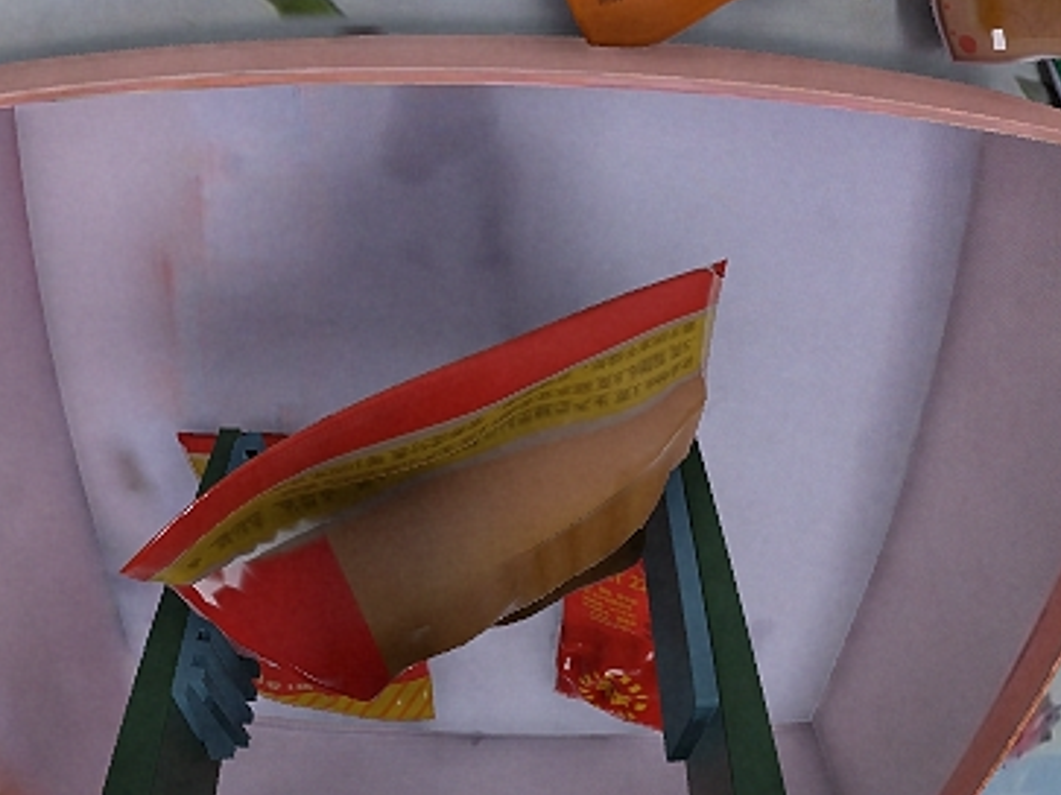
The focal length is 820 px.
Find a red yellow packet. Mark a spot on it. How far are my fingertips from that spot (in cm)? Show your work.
Where the fingertips would meet: pixel (456, 482), depth ≈ 13.6 cm
Red yellow packet: pixel (524, 512), depth ≈ 10.5 cm
Forward = object depth - fingertip depth = 10.5 - 13.6 = -3.1 cm
Right of the fingertips ≈ 1.0 cm
Down from the fingertips ≈ -0.1 cm
Distance = √(forward² + right² + down²) = √((-3.1)² + 1.0² + (-0.1)²) = 3.3 cm
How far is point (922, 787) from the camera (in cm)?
23.5
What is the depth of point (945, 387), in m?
0.252
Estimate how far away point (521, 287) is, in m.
0.250
